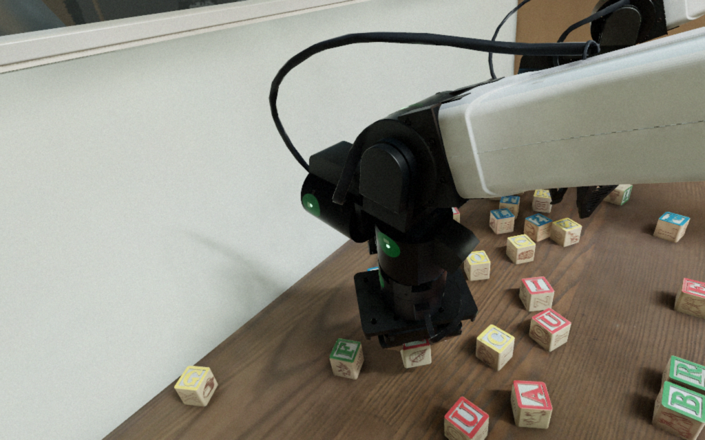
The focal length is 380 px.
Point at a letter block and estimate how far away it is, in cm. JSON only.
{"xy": [679, 403], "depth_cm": 33.0}
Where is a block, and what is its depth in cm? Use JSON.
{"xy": [191, 388], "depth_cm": 41.3}
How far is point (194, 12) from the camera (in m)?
0.378
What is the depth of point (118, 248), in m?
0.377
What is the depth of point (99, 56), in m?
0.327
